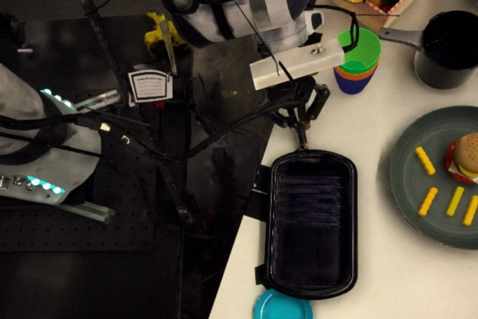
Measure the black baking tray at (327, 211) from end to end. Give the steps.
True size ≈ 25.7 cm
Endpoints: (310, 149), (310, 299)
Size in the image = 299 − 149 = 150 px
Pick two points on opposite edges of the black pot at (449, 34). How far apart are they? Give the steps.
True size ≈ 12.9 cm
Endpoints: (434, 15), (453, 88)
Size in the image = √((453 − 434)² + (88 − 15)²) = 75 px
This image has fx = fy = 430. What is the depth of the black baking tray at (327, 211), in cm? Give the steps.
Depth = focal length × true size / size in the image = 430 × 25.7 / 150 = 73.7 cm
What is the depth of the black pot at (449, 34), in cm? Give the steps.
Depth = focal length × true size / size in the image = 430 × 12.9 / 75 = 74.0 cm
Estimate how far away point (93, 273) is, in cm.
73.5
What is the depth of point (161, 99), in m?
0.76
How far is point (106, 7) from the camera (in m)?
1.84
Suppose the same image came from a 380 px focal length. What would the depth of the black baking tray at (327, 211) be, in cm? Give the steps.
Depth = focal length × true size / size in the image = 380 × 25.7 / 150 = 65.1 cm
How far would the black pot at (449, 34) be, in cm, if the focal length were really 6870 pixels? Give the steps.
Depth = focal length × true size / size in the image = 6870 × 12.9 / 75 = 1181.6 cm
